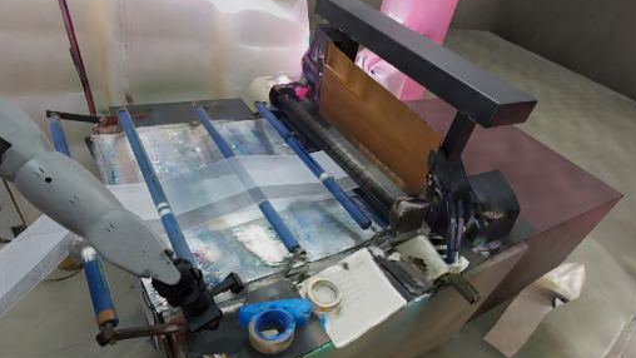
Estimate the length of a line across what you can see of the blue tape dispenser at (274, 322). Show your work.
True span: about 11.7 cm
Opposite edges: (272, 301), (279, 351)
Apparent span = sqrt((279 - 272)^2 + (351 - 301)^2) = 50 px
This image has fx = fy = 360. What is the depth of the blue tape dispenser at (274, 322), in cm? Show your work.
Distance = focal length * true span / apparent span = 360 * 11.7 / 50 = 84.2 cm
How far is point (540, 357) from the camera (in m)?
1.962
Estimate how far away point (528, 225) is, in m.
1.497
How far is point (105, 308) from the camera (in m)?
0.751
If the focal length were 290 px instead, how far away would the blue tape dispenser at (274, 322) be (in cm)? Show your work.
Distance = focal length * true span / apparent span = 290 * 11.7 / 50 = 67.9 cm
